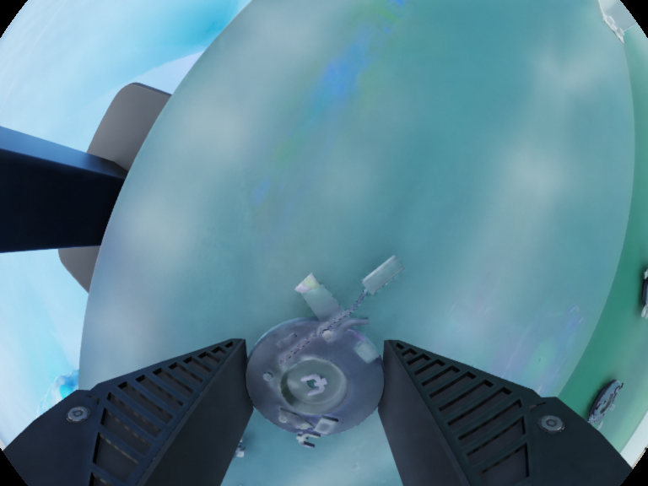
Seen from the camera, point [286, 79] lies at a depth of 9.7 centimetres.
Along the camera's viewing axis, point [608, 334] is 10.1 centimetres out.
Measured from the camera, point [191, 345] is 10.2 centimetres away.
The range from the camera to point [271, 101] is 9.7 centimetres.
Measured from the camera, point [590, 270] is 9.8 centimetres away.
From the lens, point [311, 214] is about 9.9 centimetres away.
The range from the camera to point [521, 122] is 9.6 centimetres.
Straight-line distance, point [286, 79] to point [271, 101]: 1.2 centimetres.
